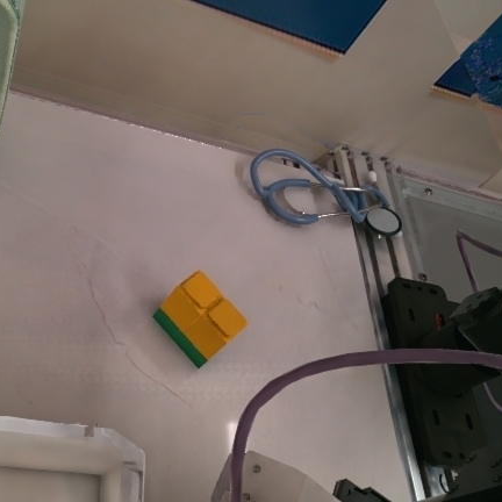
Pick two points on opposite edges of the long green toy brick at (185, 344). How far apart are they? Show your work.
Actual size ≈ 6.4 cm
Opposite edges: (155, 311), (203, 365)
Size in pixels = √((203 - 155)² + (365 - 311)²) = 72 px
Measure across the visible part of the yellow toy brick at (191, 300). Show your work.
Actual size ≈ 3.2 cm
Opposite edges: (177, 285), (203, 313)
Size in pixels = √((203 - 177)² + (313 - 285)²) = 38 px
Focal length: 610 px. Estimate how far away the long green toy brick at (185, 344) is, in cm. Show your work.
Distance from the camera = focal length × actual size / size in pixels = 610 × 6.4 / 72 = 54.2 cm
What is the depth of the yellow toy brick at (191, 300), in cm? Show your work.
Distance from the camera = focal length × actual size / size in pixels = 610 × 3.2 / 38 = 51.4 cm
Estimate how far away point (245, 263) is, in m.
0.639
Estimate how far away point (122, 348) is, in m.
0.536
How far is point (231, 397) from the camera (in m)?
0.550
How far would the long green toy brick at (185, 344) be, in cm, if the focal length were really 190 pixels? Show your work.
Distance from the camera = focal length × actual size / size in pixels = 190 × 6.4 / 72 = 16.9 cm
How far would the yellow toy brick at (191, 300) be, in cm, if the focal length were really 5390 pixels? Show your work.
Distance from the camera = focal length × actual size / size in pixels = 5390 × 3.2 / 38 = 453.9 cm
